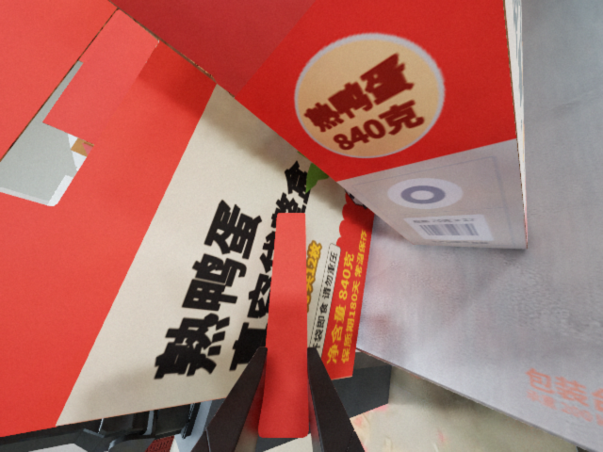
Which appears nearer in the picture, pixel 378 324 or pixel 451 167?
pixel 451 167

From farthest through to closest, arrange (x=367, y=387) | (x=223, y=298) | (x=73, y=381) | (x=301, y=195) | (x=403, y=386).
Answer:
1. (x=403, y=386)
2. (x=367, y=387)
3. (x=301, y=195)
4. (x=223, y=298)
5. (x=73, y=381)

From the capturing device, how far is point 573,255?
0.15 m

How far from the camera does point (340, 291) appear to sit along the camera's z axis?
0.22 meters

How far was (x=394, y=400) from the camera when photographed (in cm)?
81.6

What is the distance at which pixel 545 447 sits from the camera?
55.1 cm

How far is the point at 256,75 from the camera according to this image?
0.08m

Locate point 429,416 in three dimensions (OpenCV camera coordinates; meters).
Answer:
(0.457, 0.683, 0.729)

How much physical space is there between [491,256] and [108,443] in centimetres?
56.9

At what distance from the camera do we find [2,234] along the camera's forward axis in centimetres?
7.8

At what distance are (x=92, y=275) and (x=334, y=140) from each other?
131 millimetres

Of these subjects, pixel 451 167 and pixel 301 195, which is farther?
pixel 301 195

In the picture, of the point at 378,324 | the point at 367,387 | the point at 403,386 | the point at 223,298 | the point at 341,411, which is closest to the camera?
the point at 341,411

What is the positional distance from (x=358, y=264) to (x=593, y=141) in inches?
8.32

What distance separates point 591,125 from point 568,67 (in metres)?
0.07

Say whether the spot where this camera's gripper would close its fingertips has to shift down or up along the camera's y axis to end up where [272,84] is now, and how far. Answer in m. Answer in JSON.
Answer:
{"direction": "up", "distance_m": 0.116}

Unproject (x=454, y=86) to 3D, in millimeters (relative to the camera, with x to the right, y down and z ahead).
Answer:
(48, -44, 64)

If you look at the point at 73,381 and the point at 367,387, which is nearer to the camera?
the point at 73,381

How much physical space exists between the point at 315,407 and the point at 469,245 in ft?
0.64

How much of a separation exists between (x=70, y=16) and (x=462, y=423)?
3.720ft

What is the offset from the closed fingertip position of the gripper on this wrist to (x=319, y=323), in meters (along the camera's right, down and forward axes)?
(0.025, 0.032, 0.098)

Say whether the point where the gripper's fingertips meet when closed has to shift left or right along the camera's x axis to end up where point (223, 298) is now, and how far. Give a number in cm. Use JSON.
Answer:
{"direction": "left", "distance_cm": 4.4}

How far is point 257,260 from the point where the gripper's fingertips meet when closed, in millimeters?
71

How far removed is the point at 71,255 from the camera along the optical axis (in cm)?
9.0

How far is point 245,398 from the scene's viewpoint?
69 millimetres

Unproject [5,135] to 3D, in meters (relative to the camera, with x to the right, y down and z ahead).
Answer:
(-0.115, -0.035, 0.079)

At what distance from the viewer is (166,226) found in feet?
0.38
